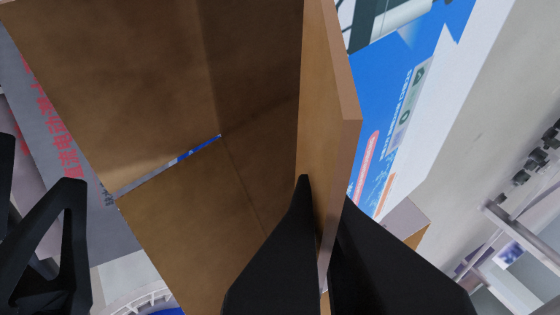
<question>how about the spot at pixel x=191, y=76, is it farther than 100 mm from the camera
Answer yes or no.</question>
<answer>Yes.</answer>
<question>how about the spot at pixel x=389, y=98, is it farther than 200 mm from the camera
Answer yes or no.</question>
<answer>Yes.</answer>
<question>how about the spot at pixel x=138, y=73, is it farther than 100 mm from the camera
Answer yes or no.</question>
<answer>Yes.</answer>
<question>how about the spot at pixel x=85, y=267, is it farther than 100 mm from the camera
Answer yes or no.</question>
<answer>Yes.</answer>
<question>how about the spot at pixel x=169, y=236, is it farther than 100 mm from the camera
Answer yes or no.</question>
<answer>Yes.</answer>
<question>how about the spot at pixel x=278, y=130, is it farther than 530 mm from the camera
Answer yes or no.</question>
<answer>No.</answer>
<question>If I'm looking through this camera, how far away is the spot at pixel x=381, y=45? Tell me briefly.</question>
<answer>Relative to the camera, the spot at pixel x=381, y=45 sits at a depth of 214 mm.</answer>
